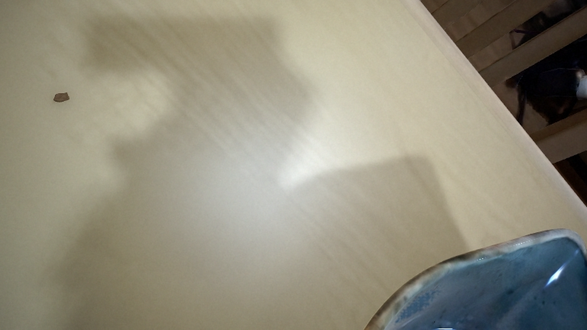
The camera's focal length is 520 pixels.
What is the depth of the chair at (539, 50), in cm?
58.8
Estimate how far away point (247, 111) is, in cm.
30.6
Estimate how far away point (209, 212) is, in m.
0.276
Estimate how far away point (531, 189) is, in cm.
41.6
